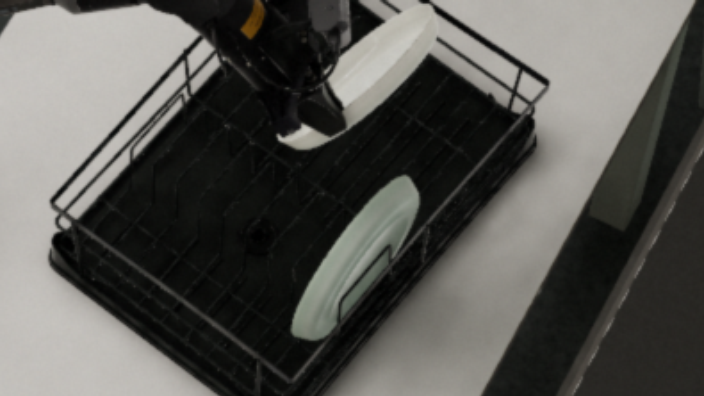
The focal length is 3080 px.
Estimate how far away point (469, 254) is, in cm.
300.4
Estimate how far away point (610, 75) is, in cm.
308.8
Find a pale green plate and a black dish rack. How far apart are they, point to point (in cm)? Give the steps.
Pale green plate: at (359, 250), depth ≈ 280.5 cm
Black dish rack: at (97, 277), depth ≈ 295.3 cm
Offset in the image plane ≈ 25.1 cm
Depth offset = 295.3 - 280.5 = 14.8 cm
Total distance = sqrt(offset in the image plane^2 + depth offset^2) = sqrt(25.1^2 + 14.8^2) = 29.1 cm
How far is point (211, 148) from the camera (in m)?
3.030
